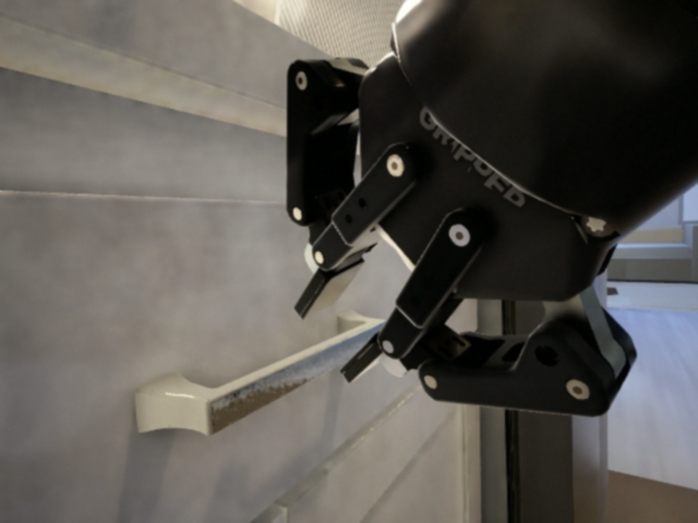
Between the surface at column 435, row 172 and the surface at column 121, row 52, the one lying at greater depth is the surface at column 121, row 52.
Between the surface at column 320, row 509 and the surface at column 98, row 372, the one lying at greater depth is the surface at column 320, row 509.
Between the surface at column 199, row 57 and the surface at column 86, row 27, the one lying at greater depth is the surface at column 199, row 57.
The camera's distance to the surface at column 575, row 271 comes out to 9.8 cm.
The Euclidean distance from the surface at column 435, row 172 to the surface at column 86, row 27 measures 11.3 cm.
As the crow flies, the surface at column 98, row 372 to the surface at column 121, row 52 is 10.6 cm.
